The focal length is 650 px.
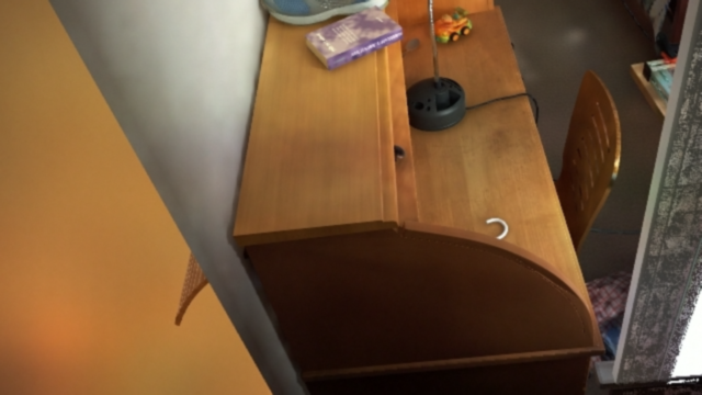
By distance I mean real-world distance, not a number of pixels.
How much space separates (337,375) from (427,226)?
445mm

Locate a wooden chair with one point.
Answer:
(579,194)

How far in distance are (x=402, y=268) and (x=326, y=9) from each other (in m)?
0.597

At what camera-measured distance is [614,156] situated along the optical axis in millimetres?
1474

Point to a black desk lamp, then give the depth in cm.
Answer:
(442,104), 172.8 cm

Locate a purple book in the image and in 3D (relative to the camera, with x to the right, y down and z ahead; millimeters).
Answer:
(373, 27), at (44, -330, 1271)

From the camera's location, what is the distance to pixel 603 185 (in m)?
1.514

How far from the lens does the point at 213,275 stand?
916mm

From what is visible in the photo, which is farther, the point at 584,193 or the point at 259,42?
the point at 584,193

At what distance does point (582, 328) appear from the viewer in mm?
1176

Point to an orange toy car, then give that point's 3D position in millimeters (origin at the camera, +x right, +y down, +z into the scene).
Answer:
(446,25), at (289, -516, 1960)

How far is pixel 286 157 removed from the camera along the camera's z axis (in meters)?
1.089

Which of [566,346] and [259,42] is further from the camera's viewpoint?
[259,42]

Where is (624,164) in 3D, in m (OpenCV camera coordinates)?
(1.045, -0.128, 2.490)

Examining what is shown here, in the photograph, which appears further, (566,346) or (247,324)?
(566,346)

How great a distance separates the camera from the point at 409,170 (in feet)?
3.596

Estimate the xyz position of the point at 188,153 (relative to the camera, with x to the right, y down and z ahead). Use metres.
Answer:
(-0.220, -0.060, 0.880)

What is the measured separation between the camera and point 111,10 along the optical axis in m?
0.710

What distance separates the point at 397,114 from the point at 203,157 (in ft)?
1.345

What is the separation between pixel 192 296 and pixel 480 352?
1.796ft

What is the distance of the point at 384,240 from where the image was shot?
1004 millimetres
